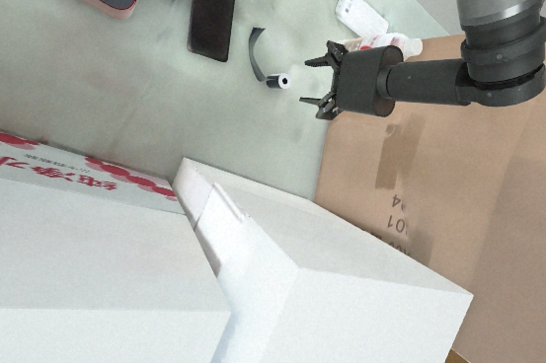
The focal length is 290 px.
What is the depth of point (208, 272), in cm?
30.3
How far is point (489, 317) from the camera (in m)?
0.428
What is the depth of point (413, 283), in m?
0.337
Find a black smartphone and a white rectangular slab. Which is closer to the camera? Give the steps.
Black smartphone: at (208, 29), depth: about 55.6 cm
White rectangular slab: at (357, 23), depth: about 72.4 cm
Depths: 55.6 < 72.4
Closer: black smartphone
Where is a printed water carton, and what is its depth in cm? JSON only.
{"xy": [141, 190], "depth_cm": 46.6}
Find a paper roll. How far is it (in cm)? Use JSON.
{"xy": [281, 81], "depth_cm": 61.3}
